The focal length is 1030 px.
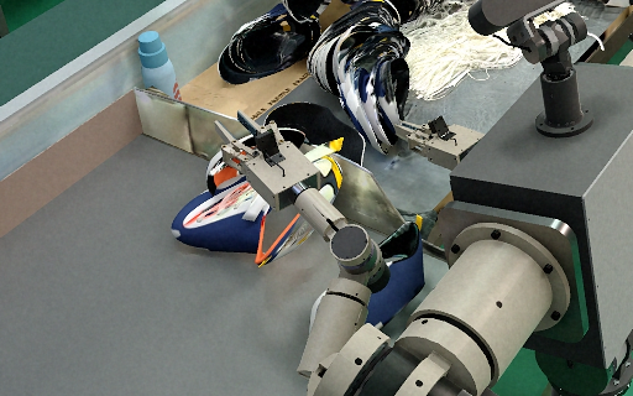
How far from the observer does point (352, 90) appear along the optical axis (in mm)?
2062

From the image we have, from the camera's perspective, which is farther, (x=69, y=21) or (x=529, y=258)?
(x=69, y=21)

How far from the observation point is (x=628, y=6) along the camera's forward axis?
2.487 m

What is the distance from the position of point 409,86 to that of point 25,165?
2.741 feet

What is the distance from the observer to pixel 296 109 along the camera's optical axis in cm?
208.9

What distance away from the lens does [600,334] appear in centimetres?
125.0

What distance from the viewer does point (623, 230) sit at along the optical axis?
4.102 ft

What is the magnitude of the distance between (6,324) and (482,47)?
1195 millimetres

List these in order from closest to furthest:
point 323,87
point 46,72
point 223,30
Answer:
point 323,87 → point 223,30 → point 46,72

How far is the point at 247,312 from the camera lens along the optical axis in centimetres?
178.3

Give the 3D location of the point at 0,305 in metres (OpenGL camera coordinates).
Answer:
(-0.570, -0.193, -1.851)

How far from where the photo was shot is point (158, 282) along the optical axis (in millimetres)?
1860

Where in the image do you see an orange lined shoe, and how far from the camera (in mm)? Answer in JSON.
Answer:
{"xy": [245, 222], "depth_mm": 1853}

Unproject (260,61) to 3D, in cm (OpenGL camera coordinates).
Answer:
(-13.0, 31.6, -237.4)

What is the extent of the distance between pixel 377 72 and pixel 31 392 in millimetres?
918

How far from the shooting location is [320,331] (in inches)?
55.24

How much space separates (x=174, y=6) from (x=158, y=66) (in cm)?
15.8

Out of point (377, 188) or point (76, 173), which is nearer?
point (377, 188)
